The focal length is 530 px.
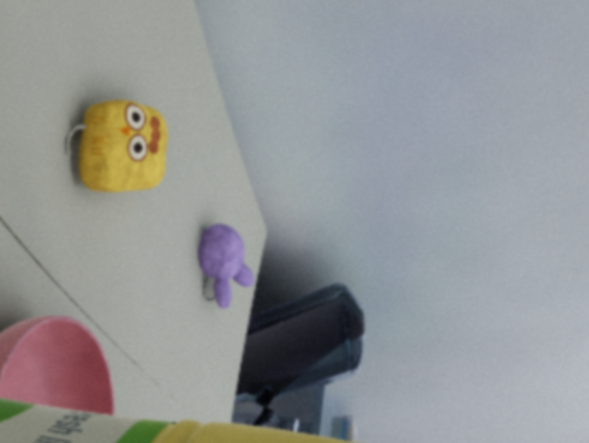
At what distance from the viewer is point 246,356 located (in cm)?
103.1

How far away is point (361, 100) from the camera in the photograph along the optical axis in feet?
2.295

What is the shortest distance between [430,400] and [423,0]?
136.9 cm

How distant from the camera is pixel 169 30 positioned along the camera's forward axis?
55.1 cm

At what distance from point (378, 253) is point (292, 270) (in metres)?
0.189

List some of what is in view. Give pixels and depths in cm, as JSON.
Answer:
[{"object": "purple plush toy", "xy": [224, 254], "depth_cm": 65.2}, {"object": "yellow plush toy", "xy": [136, 150], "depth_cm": 42.7}]

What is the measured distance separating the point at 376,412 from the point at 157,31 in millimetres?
1571

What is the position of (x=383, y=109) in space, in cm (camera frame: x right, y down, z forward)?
(12.0, -15.4, 70.5)

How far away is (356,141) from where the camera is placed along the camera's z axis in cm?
76.2

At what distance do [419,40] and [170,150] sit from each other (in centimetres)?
32.2

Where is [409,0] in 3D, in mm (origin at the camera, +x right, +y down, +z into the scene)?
(126, -257, 567)

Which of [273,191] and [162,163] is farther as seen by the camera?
[273,191]

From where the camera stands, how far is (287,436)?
133 mm

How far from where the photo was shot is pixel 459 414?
5.568 ft

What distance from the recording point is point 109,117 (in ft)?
1.305

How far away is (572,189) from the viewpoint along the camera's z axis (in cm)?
75.8
